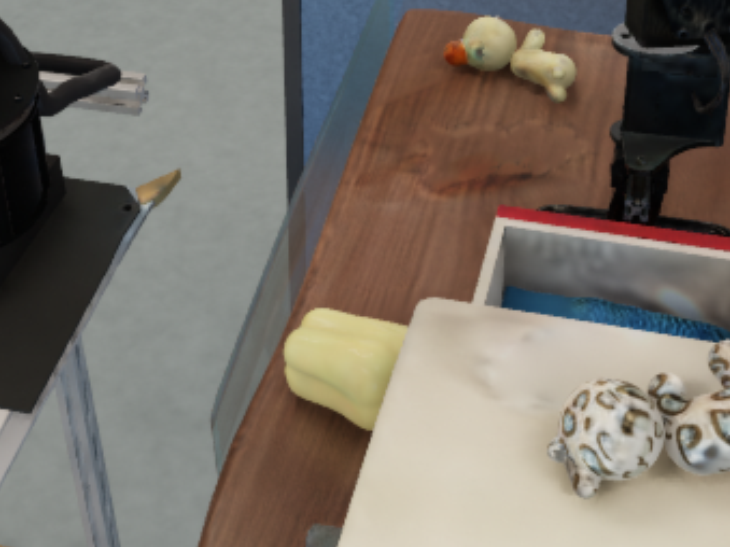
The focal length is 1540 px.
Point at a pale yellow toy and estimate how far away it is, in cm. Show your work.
Position in the image: (483, 39)
Edge pixels: (463, 36), (574, 76)
Size in the image = √((574 − 463)² + (76 − 36)²) = 118 px
Actual size ≈ 7.1 cm
Depth = focal length × actual size / size in the image = 1540 × 7.1 / 118 = 92.7 cm
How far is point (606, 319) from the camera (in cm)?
68.2
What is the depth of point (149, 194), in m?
0.842
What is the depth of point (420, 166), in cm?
86.0
